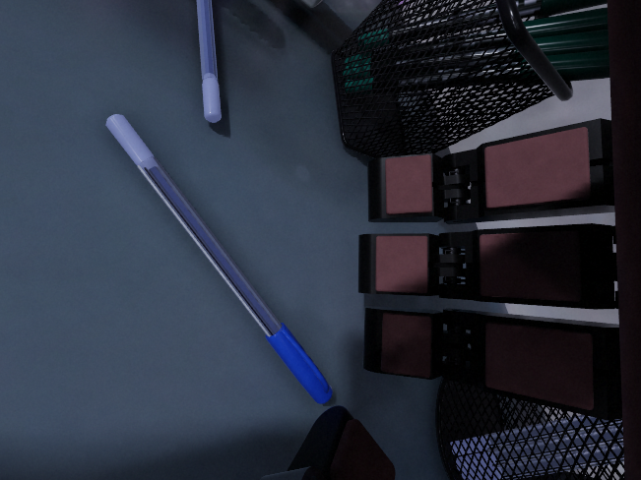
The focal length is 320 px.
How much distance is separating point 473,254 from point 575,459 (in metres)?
0.102

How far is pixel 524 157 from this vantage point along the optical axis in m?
0.118

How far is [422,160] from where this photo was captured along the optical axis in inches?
5.19

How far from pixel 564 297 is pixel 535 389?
0.032m

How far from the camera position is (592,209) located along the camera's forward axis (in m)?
0.114

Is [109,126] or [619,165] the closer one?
[619,165]

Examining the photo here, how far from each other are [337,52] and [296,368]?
19.3 cm

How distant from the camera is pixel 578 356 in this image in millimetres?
105

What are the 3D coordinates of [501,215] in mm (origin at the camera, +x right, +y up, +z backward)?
(69, 9, -127)

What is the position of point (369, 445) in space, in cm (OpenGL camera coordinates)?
(1.5, -6.3, -9.5)

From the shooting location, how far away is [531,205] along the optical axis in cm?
11.7

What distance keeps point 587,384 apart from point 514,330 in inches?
0.91

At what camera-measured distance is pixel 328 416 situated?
104mm

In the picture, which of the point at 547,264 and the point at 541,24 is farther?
the point at 541,24

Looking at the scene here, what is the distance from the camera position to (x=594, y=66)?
0.528 feet

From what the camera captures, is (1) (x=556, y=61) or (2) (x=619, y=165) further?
(1) (x=556, y=61)

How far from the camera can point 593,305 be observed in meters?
0.108
